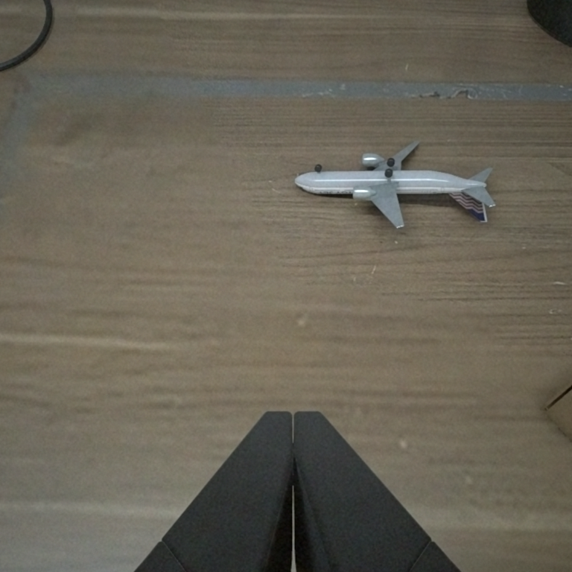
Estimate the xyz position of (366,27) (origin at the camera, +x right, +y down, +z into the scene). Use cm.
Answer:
(7.5, -24.1, 56.8)

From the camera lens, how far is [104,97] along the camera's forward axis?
0.524m

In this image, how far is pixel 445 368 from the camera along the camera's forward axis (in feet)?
1.317

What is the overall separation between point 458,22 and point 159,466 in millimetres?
475

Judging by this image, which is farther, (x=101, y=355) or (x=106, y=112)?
(x=106, y=112)

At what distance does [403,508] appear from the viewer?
2.54 inches

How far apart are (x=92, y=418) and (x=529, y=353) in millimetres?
288

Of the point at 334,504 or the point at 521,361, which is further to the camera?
the point at 521,361

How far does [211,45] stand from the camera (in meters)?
0.556

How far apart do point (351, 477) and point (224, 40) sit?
21.73 inches

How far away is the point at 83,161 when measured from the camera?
1.603 feet

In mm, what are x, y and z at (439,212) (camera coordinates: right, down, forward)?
(117, -56, 464)

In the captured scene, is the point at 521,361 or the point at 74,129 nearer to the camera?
the point at 521,361

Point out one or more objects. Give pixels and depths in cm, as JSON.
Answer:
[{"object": "small grey toy", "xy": [426, 182], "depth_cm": 43.8}]

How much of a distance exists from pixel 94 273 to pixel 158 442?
0.443ft

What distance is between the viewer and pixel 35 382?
0.397m

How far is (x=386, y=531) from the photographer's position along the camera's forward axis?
0.061 meters

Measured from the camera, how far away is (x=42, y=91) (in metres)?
0.527
